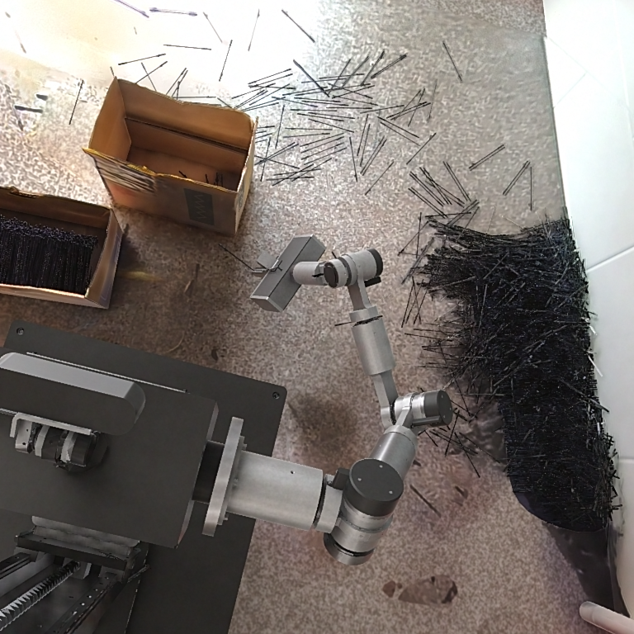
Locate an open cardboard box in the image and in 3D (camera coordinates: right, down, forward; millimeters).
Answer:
(149, 158), at (-395, -373, 1627)

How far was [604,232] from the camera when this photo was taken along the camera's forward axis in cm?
158.0

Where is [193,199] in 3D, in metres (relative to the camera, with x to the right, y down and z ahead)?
(-0.256, -0.244, 1.429)

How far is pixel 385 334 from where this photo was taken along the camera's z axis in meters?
1.222

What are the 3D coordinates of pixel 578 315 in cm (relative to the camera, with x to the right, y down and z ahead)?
(61.8, -0.3, 163.2)

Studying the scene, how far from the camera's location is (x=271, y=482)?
0.887m

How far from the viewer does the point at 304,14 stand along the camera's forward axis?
1.757 metres

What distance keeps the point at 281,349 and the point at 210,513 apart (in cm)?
76.2

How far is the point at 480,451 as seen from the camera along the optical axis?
160.4cm

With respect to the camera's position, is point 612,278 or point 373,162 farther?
point 373,162

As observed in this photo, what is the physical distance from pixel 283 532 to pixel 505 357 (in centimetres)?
64.5

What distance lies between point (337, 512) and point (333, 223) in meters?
0.906

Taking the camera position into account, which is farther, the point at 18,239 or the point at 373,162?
the point at 373,162

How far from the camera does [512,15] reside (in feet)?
6.017

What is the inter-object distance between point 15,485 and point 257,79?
1.215m

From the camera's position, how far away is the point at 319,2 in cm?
176.9

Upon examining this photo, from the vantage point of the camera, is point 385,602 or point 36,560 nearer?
point 36,560

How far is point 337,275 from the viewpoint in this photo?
1.192 meters
